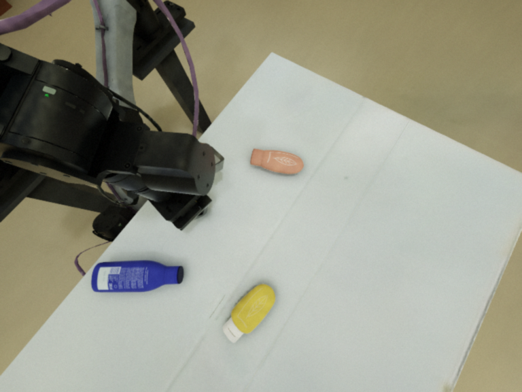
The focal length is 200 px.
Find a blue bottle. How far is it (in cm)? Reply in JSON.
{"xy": [110, 275], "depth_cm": 34.6}
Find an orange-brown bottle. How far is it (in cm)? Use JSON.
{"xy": [272, 161], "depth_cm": 38.5}
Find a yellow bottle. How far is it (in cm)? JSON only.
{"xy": [254, 312], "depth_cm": 31.9}
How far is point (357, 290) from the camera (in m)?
0.341
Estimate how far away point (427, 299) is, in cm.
33.0
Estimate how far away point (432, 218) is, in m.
0.362
